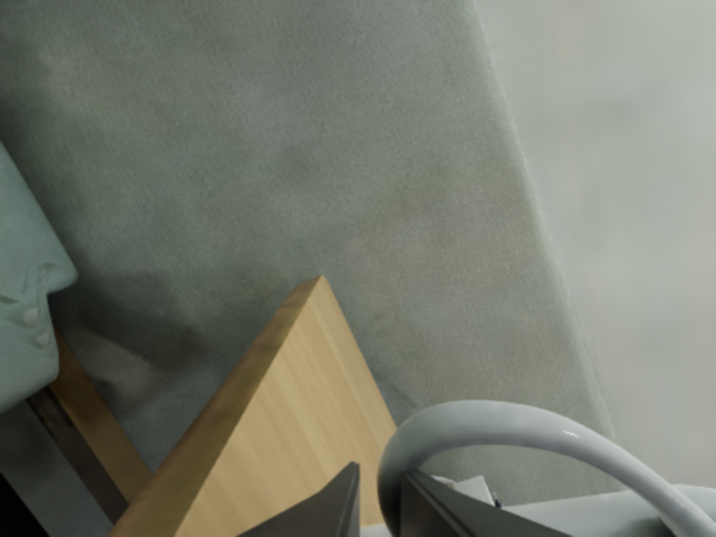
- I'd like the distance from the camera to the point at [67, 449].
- about 25.2 inches
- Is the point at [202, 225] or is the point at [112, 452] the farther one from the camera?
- the point at [112, 452]
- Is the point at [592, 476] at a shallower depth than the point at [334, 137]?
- no
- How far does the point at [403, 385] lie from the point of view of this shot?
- about 22.9 inches
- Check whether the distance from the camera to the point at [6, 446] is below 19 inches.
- no
